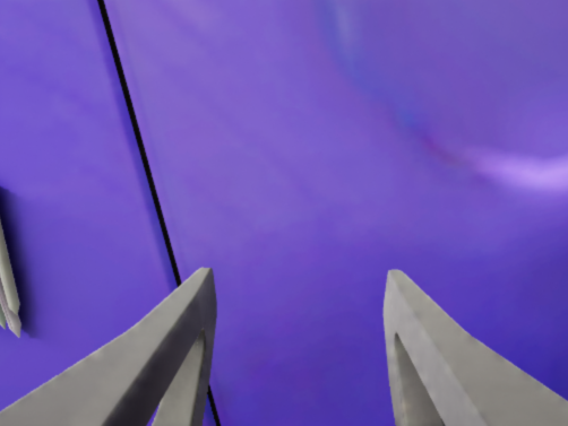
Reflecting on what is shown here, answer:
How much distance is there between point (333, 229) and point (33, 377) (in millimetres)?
126

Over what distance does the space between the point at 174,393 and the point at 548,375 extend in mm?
159

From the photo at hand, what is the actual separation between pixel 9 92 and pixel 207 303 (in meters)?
0.105

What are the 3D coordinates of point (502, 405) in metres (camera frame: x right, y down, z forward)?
(0.028, 0.025, 0.065)

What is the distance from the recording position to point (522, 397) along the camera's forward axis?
0.067 m

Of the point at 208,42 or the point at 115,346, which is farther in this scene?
the point at 208,42

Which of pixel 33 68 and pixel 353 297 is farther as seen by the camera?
pixel 353 297

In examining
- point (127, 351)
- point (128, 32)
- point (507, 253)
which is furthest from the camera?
point (507, 253)

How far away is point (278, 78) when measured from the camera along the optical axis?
6.47 inches

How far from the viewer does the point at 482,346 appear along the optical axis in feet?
0.264

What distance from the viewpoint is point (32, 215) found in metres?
0.174

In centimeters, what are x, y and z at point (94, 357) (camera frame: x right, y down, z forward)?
(-2.9, 2.2, 7.7)

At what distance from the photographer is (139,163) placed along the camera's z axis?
17.0 cm

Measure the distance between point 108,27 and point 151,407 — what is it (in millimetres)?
128

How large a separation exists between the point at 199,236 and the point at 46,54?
7.6 cm

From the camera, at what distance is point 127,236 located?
177 mm

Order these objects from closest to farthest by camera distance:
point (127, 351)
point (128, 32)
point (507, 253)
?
point (127, 351), point (128, 32), point (507, 253)

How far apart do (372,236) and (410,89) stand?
5.2 cm

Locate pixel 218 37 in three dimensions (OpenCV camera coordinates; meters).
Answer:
(-0.021, -0.056, 0.160)

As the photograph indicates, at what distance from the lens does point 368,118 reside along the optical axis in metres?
0.169

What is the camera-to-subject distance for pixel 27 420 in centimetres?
6.2

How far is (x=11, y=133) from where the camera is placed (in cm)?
16.6

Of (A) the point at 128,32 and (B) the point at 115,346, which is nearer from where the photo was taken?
(B) the point at 115,346
